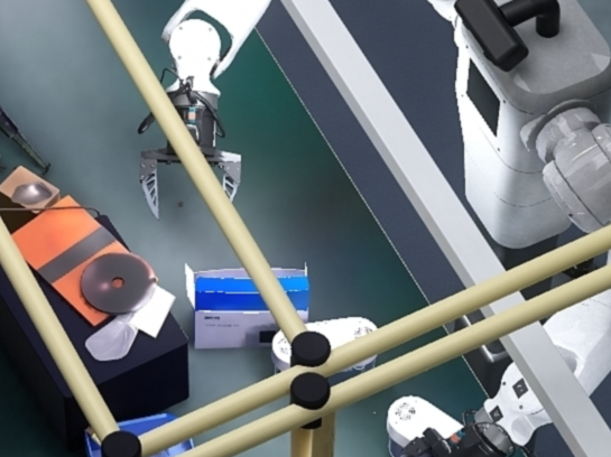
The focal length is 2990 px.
**Question:** From the camera's point of view, is the dark round disc located at x=130, y=267 more than 3 metres away?
**Answer:** yes

**Question:** need distance the orange box located at x=84, y=240 to the white paper sheet located at x=153, y=320
**Answer:** 0.18 metres

**Question:** Tell me the distance from the viewpoint to the orange box located at x=84, y=240.
**Answer:** 4.45 metres

**Question:** Measure the surface at x=602, y=11 to the dark round disc located at x=130, y=267, straight line.
**Answer:** 1.79 metres

**Question:** How much is the distance from the surface at x=109, y=339 to the soldering iron located at x=5, y=122?
**Answer:** 0.53 metres

**Question:** Where along the depth axis is the white paper sheet located at x=153, y=320, counting from the camera?
**Answer:** 4.37 metres

